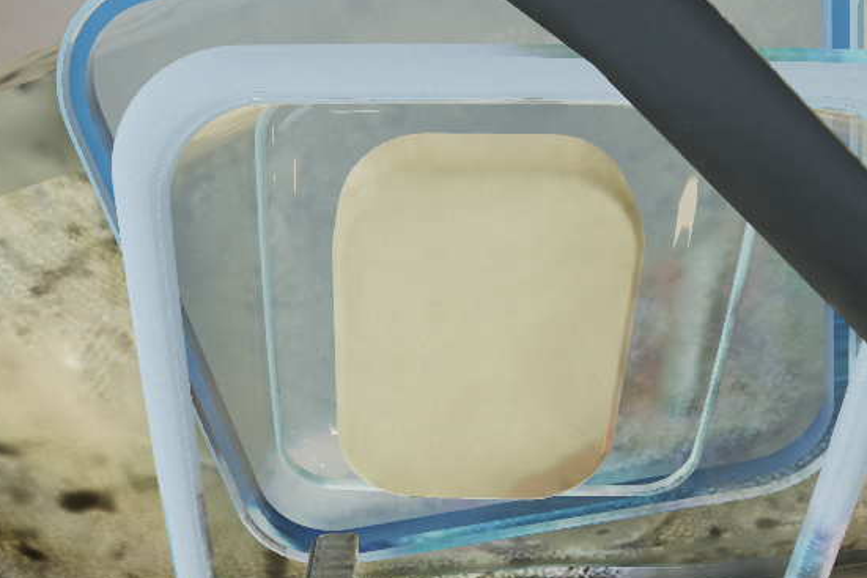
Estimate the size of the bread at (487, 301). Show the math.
True size ~ 9.0 cm
Edge pixels: (485, 499), (489, 134)
Size in the image = sqrt((489 - 485)**2 + (499 - 134)**2) = 365 px
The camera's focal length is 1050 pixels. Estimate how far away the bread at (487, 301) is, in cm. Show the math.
Depth = focal length * true size / size in the image = 1050 * 9.0 / 365 = 25.9 cm
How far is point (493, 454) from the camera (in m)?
0.26
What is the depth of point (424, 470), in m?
0.26
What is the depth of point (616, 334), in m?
0.24
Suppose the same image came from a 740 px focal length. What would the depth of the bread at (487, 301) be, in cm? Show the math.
Depth = focal length * true size / size in the image = 740 * 9.0 / 365 = 18.2 cm
